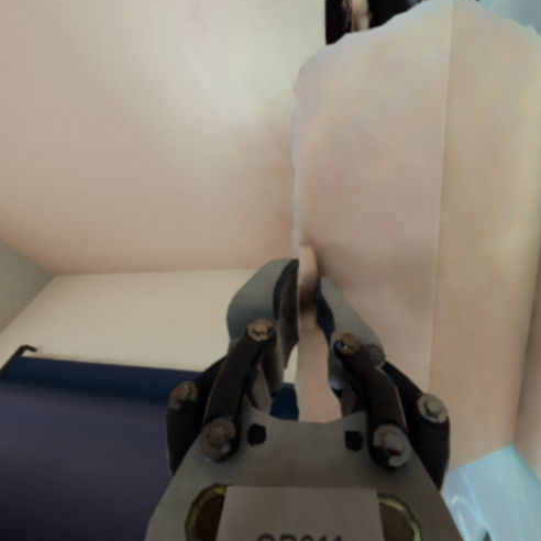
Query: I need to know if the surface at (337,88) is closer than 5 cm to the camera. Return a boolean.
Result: False
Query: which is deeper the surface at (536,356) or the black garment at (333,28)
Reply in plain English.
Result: The more distant is the black garment at (333,28).
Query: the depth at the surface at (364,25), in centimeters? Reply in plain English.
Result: Close to 34 cm.
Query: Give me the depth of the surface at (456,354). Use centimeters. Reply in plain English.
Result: Roughly 11 cm from the viewpoint.
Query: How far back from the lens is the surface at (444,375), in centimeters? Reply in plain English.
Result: Depth: 11 cm.
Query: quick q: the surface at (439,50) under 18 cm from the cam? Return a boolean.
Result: True
